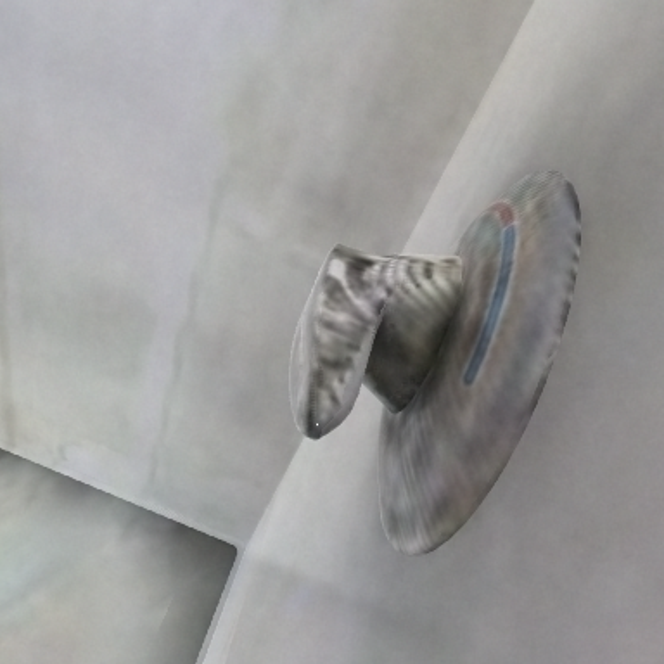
Query: Tell me the distance between the camera and the point at (x=249, y=336).
A) 90.0 in
B) 18.1 in
C) 30.9 in
D) 52.7 in
Result: C
Query: Tell me the distance between the camera and the point at (x=566, y=395).
A) 5.6 in
B) 3.1 in
C) 9.9 in
Result: A
Query: Tell me the distance between the camera and the point at (x=448, y=134).
A) 13.3 in
B) 31.5 in
C) 48.4 in
D) 20.5 in
Result: D
Query: Tell me the distance between the camera and the point at (x=298, y=274).
A) 27.0 in
B) 12.8 in
Result: A
